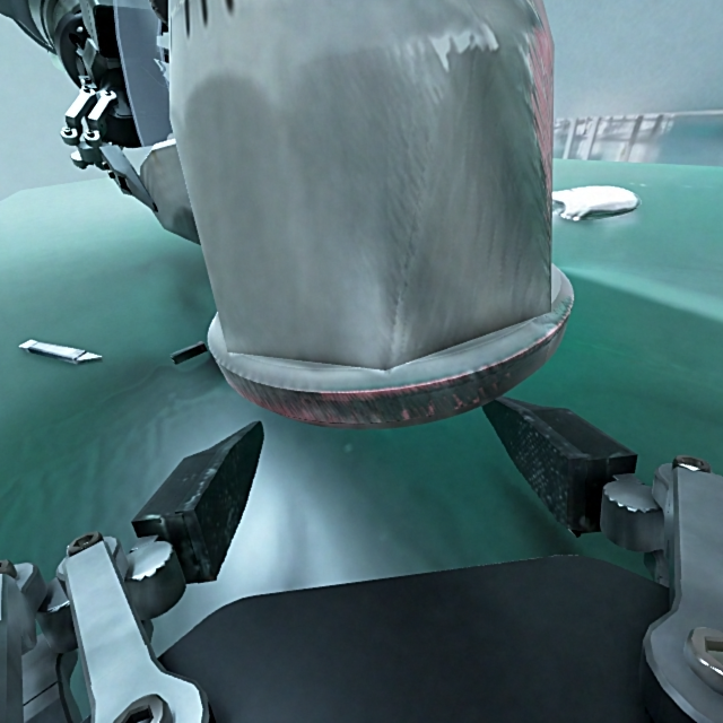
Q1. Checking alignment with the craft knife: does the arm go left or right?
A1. Left

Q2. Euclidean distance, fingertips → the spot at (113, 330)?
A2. ~270 millimeters

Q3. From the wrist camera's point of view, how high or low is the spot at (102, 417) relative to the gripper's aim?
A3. 30 millimeters down

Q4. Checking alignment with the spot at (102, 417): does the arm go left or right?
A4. Left

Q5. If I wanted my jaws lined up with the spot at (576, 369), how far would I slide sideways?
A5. 127 millimeters right

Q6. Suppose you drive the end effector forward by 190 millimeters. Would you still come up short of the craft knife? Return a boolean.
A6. False

